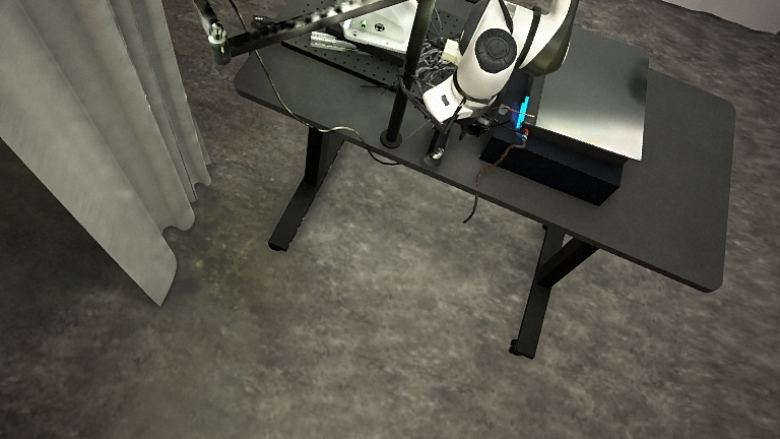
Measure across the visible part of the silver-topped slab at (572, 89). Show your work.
Real size ≈ 27.3 cm
Edges: (529, 77), (644, 110)
Size in pixels = sqrt((644 - 529)^2 + (110 - 77)^2) = 120 px
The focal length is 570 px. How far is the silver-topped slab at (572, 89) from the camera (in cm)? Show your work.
Depth = focal length * real size / size in pixels = 570 * 27.3 / 120 = 129.7 cm
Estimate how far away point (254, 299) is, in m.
1.94
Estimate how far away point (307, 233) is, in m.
2.09
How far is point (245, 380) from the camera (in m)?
1.81
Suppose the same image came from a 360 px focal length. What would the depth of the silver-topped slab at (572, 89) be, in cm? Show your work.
Depth = focal length * real size / size in pixels = 360 * 27.3 / 120 = 81.9 cm
